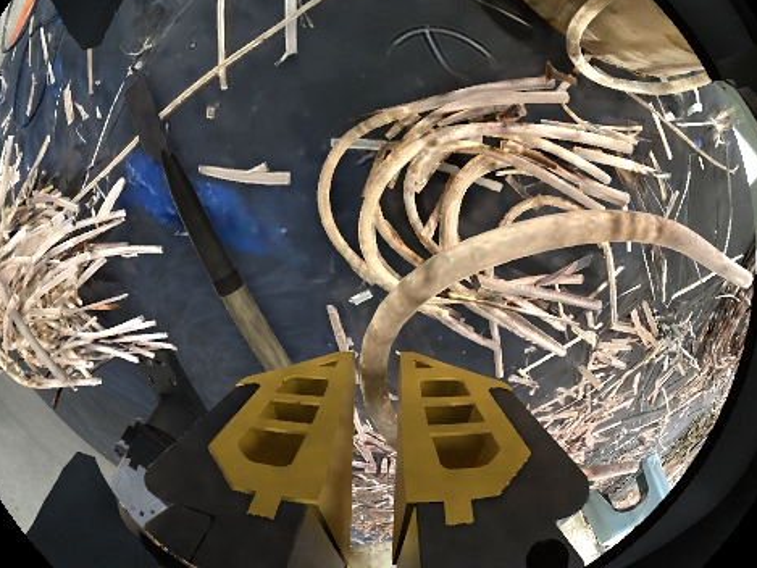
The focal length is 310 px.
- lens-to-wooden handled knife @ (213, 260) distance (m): 0.234
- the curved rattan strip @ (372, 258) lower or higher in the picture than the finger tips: higher
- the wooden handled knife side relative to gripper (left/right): left
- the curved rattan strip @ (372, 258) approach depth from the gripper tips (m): 0.108
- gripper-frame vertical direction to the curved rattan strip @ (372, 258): down
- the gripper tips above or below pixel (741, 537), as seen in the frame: above
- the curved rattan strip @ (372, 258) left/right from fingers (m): 0.007 left
